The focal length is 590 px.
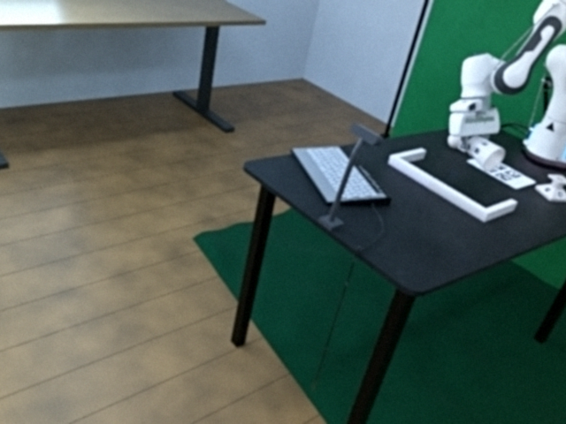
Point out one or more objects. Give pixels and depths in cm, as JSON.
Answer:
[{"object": "white lamp shade", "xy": [478, 151], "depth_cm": 188.4}]

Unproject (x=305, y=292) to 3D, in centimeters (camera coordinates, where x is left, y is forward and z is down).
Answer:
(-9.5, 248.0, 34.1)

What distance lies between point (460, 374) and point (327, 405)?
0.580 m

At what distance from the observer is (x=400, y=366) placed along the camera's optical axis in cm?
221.4

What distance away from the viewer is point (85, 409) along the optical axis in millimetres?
1802

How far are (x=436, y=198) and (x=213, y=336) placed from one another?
0.954 m

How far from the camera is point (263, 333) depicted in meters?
2.240

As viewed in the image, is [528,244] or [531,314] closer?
[528,244]

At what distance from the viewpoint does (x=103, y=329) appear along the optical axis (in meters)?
2.103

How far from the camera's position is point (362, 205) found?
5.579 ft

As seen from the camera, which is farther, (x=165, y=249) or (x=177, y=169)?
(x=177, y=169)

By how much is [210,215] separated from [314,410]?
120.2cm

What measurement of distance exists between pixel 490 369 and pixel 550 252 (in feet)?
2.771

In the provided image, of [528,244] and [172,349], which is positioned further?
[172,349]

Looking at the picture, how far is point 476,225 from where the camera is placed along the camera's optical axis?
1.732 meters

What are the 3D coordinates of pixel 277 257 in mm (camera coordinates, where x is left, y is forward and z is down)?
(26, 2670, 207)

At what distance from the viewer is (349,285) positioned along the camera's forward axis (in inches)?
102.16

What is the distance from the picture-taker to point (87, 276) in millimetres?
2328
